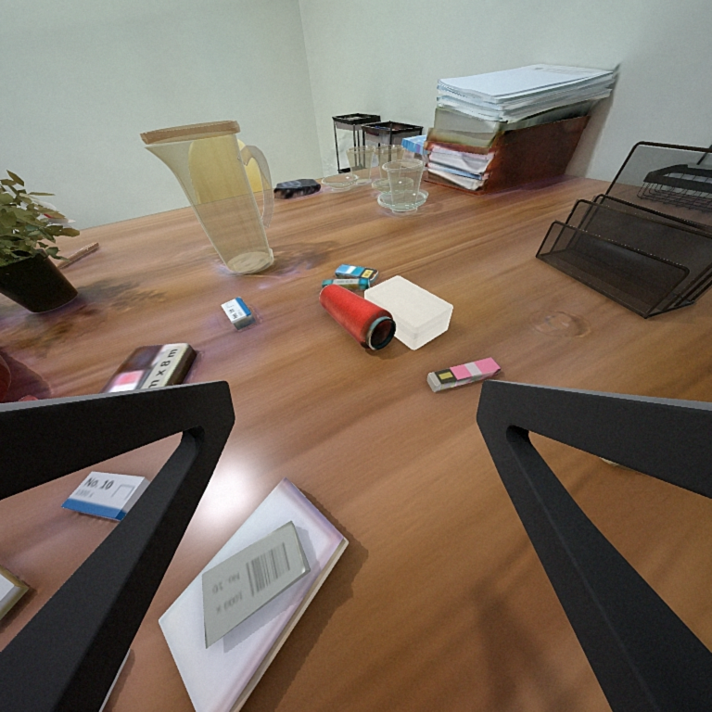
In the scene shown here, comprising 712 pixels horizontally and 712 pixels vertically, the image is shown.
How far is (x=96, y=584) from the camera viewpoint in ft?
0.137

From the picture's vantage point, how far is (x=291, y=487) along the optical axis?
0.180 m

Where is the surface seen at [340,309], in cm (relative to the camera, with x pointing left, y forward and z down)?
(1.9, 30.2, -5.7)

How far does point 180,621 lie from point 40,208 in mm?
529

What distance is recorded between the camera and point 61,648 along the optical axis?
0.036 m

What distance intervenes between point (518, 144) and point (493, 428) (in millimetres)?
848

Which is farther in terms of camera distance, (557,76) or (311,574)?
(557,76)

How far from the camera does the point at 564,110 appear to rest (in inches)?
23.69

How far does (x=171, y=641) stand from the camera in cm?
13.4

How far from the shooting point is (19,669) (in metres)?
0.035

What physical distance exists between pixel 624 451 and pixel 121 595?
0.270 feet

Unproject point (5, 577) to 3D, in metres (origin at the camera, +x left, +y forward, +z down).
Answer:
(0.237, 0.167, 0.150)

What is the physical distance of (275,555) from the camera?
14.4 centimetres

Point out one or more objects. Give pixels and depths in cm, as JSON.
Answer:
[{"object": "small box", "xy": [255, 587], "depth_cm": 13.6}, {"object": "red cylinder", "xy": [376, 335], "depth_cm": 28.6}, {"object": "reddish-brown file holder", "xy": [494, 166], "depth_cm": 61.8}, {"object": "black mesh letter sorter", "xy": [637, 267], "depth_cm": 29.3}, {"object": "pitcher", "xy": [207, 168], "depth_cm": 33.3}]

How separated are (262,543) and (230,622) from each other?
3.4 centimetres

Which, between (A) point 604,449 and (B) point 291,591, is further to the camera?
(B) point 291,591

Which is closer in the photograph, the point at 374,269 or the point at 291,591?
the point at 291,591

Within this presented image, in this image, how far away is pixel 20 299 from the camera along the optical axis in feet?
1.291
